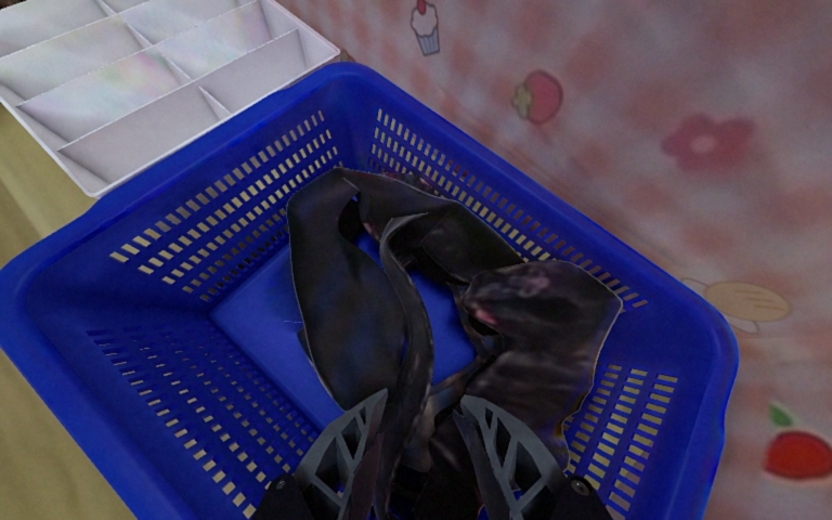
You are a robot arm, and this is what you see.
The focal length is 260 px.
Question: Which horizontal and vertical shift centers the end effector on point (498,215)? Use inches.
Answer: right by 2.5, then up by 3.8

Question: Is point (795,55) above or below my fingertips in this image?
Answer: Above.

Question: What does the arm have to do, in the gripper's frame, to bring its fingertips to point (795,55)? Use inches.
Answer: right by 6.3, then up by 6.7, then forward by 0.3

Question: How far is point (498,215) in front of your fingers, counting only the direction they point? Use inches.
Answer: 3.7

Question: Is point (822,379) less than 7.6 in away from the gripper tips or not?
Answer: Nope.

